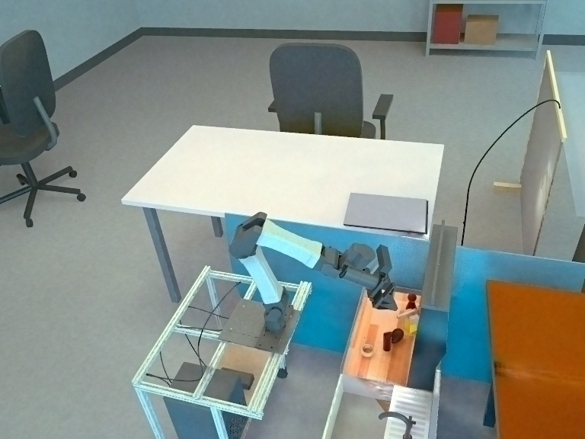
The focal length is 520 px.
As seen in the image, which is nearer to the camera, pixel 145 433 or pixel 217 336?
pixel 217 336

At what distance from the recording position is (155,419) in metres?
1.75

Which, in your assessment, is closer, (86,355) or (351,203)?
(351,203)

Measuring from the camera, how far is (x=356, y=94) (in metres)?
2.52

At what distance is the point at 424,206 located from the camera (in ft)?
6.59

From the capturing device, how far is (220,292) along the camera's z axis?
2744mm

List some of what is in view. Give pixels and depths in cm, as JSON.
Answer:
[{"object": "flat grey slab", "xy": [404, 221], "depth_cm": 194.3}]

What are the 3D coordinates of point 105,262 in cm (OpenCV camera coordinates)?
(-108.2, 24.9, 301.5)

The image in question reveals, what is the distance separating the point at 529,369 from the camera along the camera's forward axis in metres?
1.40

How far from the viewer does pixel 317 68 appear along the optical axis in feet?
8.12

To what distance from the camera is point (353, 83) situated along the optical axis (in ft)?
8.13

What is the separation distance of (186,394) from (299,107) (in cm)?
159.2

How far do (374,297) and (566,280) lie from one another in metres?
0.70

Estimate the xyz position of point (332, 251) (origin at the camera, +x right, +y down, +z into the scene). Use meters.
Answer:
(0.115, 0.091, 1.501)

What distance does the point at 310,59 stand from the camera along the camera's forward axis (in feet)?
8.04

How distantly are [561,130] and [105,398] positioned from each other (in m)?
2.24

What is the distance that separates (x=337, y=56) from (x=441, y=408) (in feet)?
5.22

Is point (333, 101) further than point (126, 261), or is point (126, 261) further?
point (126, 261)
